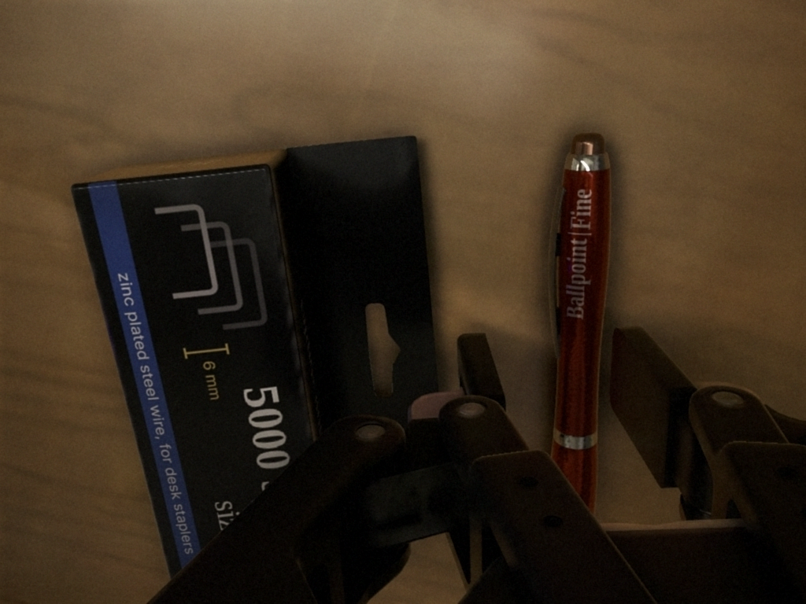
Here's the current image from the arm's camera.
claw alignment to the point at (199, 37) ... 3 in left, 3 in up
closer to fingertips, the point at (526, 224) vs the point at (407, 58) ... the point at (526, 224)
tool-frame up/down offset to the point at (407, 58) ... 3 in up
